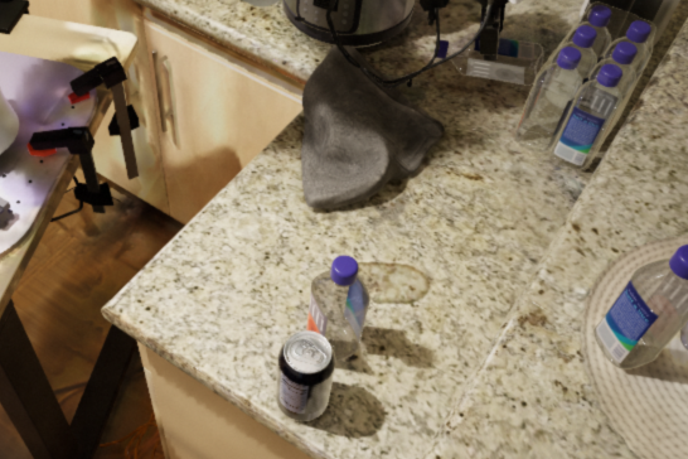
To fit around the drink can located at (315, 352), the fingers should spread 0.06 m.
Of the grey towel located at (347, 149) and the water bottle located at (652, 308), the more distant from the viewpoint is the grey towel.
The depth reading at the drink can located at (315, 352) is 0.86 m.
